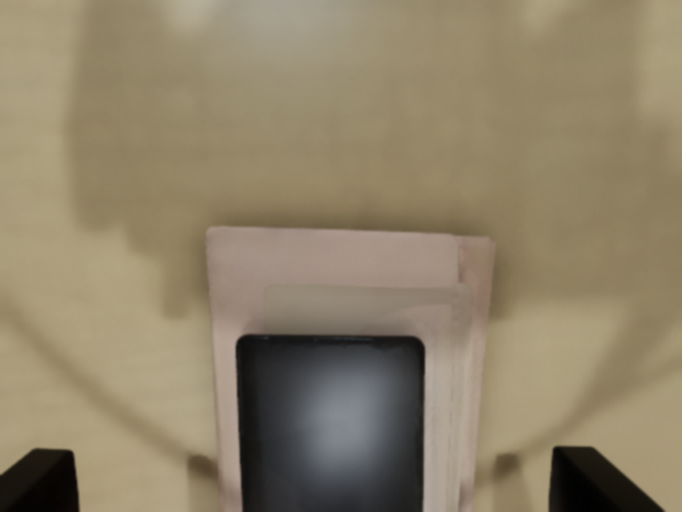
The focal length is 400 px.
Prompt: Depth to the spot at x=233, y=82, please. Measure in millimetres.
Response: 113 millimetres

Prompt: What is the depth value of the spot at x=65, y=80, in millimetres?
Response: 113 millimetres

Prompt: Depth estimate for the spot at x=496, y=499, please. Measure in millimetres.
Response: 128 millimetres

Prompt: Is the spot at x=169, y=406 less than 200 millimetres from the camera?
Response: yes

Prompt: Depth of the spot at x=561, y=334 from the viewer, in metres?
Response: 0.121 metres

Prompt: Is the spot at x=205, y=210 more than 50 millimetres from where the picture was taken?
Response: yes

